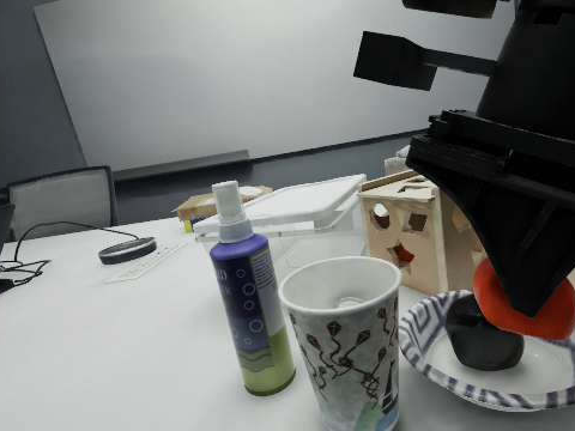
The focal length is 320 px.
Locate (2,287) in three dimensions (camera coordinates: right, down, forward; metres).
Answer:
(-0.642, 0.166, 0.787)

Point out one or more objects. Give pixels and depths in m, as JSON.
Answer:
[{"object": "paper cup", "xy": [338, 358], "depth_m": 0.203}, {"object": "storage box lid", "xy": [314, 210], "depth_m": 0.384}, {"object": "blue spray bottle", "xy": [248, 274], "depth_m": 0.266}]

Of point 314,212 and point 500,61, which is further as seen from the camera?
point 314,212

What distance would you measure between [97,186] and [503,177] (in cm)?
177.8

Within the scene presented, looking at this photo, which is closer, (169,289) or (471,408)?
(471,408)

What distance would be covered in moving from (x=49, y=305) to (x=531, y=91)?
781 millimetres

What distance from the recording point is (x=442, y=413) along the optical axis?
9.14 inches

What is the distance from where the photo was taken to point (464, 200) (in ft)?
0.573

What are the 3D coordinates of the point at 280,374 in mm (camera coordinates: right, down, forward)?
(-5, 143, 289)

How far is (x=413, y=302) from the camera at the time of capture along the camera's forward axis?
38.6 cm

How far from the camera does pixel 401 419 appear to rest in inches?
9.28

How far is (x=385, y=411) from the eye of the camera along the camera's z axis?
0.720 ft

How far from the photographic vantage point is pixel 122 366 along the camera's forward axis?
0.387 metres

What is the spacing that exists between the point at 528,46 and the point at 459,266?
27.5 centimetres

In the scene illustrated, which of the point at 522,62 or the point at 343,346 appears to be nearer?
the point at 522,62

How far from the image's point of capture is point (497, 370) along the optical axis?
0.827ft

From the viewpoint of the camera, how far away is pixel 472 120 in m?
0.168

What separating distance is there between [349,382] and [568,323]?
13.8cm
